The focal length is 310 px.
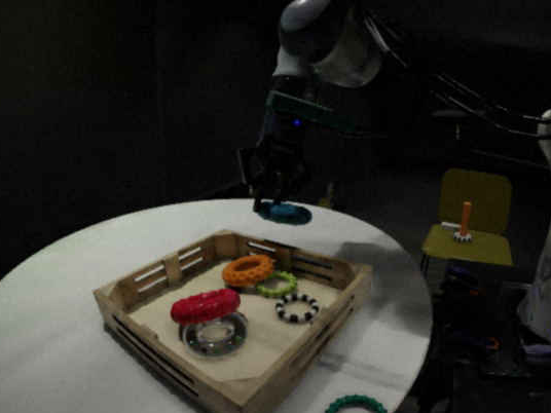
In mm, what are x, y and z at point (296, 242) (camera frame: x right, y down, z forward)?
(44, 76, 646)

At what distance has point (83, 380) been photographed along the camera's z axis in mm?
285

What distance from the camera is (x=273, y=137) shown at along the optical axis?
48.4 centimetres

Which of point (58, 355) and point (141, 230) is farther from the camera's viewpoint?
point (141, 230)

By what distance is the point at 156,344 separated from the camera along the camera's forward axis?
0.285 metres

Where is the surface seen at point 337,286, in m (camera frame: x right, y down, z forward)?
(0.095, 0.122, 0.460)

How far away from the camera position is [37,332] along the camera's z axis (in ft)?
1.186

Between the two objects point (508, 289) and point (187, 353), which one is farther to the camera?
point (508, 289)

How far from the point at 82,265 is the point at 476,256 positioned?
1450mm

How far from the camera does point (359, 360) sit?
317mm

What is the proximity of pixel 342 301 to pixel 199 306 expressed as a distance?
0.557ft

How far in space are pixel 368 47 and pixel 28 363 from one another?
65.4 centimetres

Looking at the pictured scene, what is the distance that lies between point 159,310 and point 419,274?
0.430 m

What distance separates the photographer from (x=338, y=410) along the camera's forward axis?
247 millimetres

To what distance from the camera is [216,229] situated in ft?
2.443

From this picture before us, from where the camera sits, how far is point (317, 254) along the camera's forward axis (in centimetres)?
47.2
